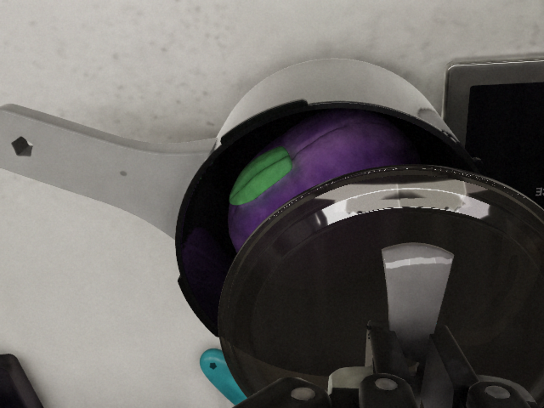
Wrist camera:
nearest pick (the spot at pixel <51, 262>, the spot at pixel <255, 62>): The spot at pixel <255, 62>.
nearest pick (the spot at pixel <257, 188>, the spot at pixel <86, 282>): The spot at pixel <257, 188>.
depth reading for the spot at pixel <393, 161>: 21.9 cm.
